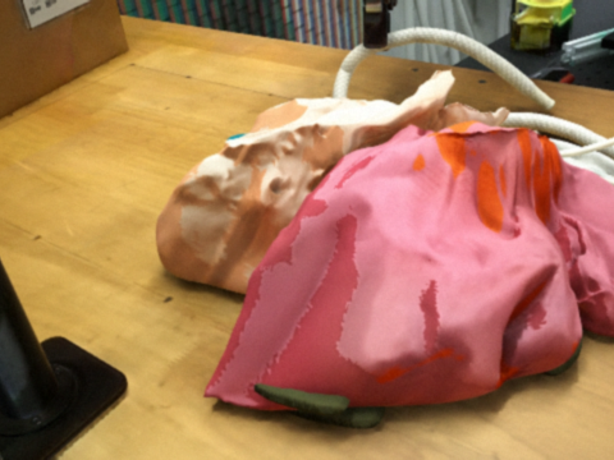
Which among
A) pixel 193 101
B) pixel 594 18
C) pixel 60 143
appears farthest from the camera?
pixel 594 18

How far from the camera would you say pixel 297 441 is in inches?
14.19

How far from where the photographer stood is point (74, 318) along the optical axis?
0.461 meters

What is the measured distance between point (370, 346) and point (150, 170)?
35.0cm

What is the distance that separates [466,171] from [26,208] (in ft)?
1.300

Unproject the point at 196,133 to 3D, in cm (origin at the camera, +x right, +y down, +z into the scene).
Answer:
(-11.0, -9.6, 68.0)

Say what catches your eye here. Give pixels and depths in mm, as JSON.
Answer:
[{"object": "radish plush toy", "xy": [326, 410], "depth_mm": 350}, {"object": "pink cloth", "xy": [453, 316], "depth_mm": 342}, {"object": "thick white rope", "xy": [485, 56], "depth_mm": 613}]

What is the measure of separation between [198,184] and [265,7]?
52.99 inches

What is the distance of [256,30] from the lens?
168.0 cm

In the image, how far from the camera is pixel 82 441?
0.374 meters

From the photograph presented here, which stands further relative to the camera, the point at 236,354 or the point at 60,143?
the point at 60,143

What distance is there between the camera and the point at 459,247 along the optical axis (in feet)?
1.152

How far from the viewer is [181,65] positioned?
2.764ft

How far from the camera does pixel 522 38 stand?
3.418 ft

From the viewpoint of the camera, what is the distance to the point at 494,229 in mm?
374

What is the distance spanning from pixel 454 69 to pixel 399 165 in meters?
0.423

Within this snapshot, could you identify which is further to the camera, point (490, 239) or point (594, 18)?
point (594, 18)

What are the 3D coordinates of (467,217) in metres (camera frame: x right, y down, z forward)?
(0.086, -0.006, 0.368)
